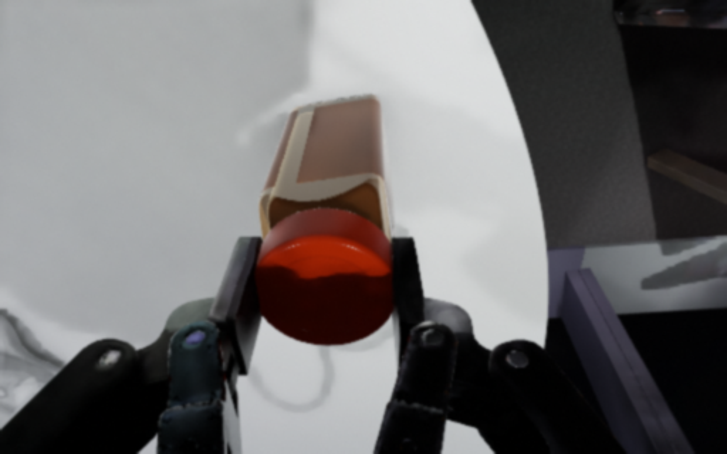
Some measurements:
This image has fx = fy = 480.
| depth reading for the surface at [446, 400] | 100 mm |
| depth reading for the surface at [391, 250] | 146 mm |
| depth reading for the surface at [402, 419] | 92 mm |
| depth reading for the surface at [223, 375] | 106 mm |
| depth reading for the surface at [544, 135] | 1029 mm |
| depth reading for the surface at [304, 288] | 142 mm |
